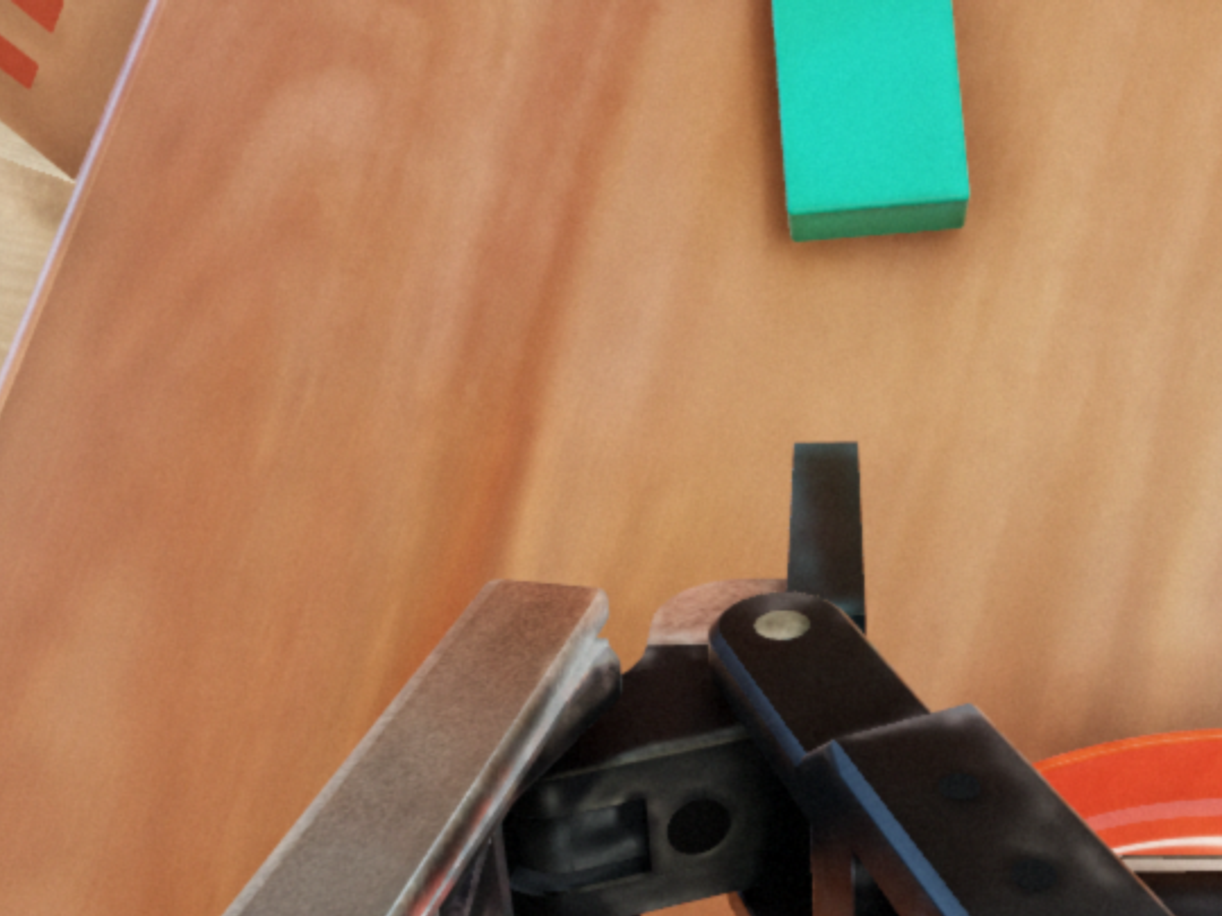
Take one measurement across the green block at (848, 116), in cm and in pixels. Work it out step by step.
Actual size ≈ 2.9 cm
Edges: (781, 121), (961, 108)
Apparent size = √((961 − 781)² + (121 − 108)²) = 180 px
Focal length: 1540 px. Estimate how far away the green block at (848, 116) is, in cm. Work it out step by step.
Distance from the camera = focal length × actual size / apparent size = 1540 × 2.9 / 180 = 24.8 cm
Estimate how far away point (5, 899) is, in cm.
24.7
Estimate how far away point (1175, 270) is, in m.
0.256
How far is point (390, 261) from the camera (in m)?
0.263
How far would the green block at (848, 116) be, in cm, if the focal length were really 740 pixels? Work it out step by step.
Distance from the camera = focal length × actual size / apparent size = 740 × 2.9 / 180 = 11.9 cm
